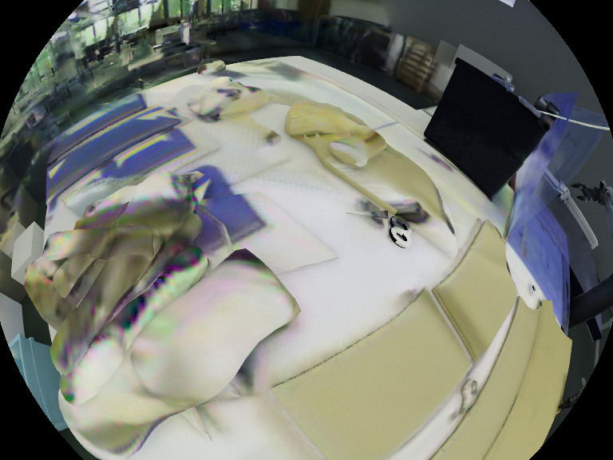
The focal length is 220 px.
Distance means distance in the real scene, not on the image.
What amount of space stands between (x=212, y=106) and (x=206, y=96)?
0.254 feet

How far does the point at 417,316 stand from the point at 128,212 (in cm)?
50.8

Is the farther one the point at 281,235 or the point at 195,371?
the point at 281,235

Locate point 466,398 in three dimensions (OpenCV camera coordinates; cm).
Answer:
(29.1, 30.7, 24.0)

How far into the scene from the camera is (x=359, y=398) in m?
0.247

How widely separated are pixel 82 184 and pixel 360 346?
2.567 feet

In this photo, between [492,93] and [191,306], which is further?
[492,93]

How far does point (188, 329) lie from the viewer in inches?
8.48

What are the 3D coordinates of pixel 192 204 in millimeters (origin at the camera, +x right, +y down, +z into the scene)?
(-212, -48, 372)

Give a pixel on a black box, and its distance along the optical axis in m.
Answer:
[475, 118], 0.511 m

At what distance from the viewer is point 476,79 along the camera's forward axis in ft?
1.432

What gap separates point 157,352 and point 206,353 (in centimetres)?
6.2

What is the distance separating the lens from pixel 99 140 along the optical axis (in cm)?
49.5

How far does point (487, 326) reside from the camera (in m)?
0.319

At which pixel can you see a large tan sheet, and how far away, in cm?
(543, 307), 35.2 cm

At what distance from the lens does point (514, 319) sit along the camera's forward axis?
0.338m

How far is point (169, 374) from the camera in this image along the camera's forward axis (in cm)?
18.3

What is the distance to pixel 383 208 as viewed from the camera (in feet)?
1.531

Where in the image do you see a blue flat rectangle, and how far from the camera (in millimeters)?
[86, 155], 449 millimeters

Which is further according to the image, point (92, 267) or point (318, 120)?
point (318, 120)
